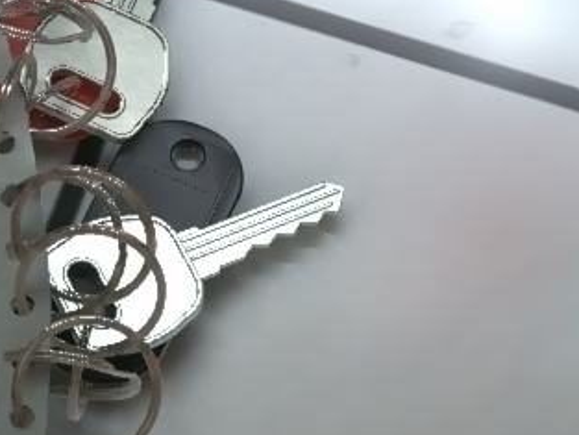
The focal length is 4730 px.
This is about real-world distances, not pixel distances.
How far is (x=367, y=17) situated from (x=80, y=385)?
3.23 inches

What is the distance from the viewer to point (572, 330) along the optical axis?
0.774 meters

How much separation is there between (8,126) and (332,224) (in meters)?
0.060

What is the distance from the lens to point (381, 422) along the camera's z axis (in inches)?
30.20

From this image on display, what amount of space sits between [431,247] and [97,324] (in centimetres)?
6.9

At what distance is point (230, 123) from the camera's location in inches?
31.07

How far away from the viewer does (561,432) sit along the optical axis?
30.17 inches

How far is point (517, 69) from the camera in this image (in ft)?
2.603

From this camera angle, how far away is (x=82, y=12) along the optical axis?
2.507ft

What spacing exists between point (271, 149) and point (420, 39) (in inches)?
1.27

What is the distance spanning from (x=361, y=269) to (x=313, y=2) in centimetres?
5.0

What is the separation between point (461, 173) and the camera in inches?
30.93

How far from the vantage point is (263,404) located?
2.521 feet

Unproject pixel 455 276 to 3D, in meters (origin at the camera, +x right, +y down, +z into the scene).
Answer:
(0.027, 0.010, 0.778)

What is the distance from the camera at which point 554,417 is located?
0.767 meters

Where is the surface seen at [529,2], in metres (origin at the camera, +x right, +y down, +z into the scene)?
(0.041, -0.036, 0.799)

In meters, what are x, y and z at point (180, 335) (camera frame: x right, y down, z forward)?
(-0.018, 0.019, 0.773)
